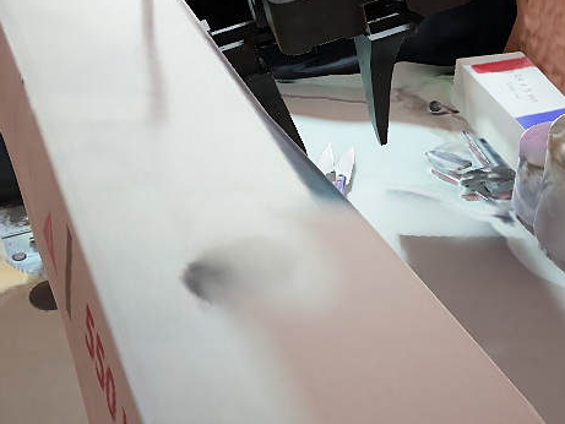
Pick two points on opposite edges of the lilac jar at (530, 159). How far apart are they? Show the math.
Real size ≈ 5.9 cm
Endpoints: (520, 216), (538, 123)
Size in the image = √((538 - 520)² + (216 - 123)²) = 95 px
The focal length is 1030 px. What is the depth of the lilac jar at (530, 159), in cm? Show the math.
Distance from the camera = focal length × real size / size in the image = 1030 × 5.9 / 95 = 64.0 cm
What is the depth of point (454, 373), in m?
0.252
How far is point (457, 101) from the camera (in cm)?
75.5
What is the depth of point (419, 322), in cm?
26.5
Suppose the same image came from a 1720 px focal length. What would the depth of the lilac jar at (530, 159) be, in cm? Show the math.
Distance from the camera = focal length × real size / size in the image = 1720 × 5.9 / 95 = 106.8 cm
